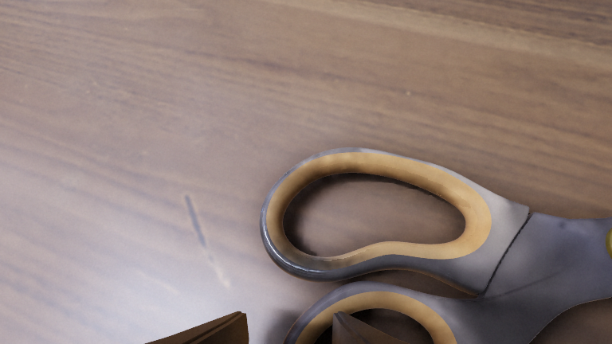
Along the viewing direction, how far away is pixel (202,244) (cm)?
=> In this image, the depth of pixel (202,244) is roughly 11.3 cm.
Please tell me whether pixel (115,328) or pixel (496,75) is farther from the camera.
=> Given pixel (115,328) and pixel (496,75), the farther one from the lens is pixel (496,75).
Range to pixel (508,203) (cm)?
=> The distance from the camera to pixel (508,203) comes out to 9.6 cm.
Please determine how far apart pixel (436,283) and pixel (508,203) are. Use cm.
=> As the crow flies, pixel (436,283) to pixel (508,203) is 3.2 cm.
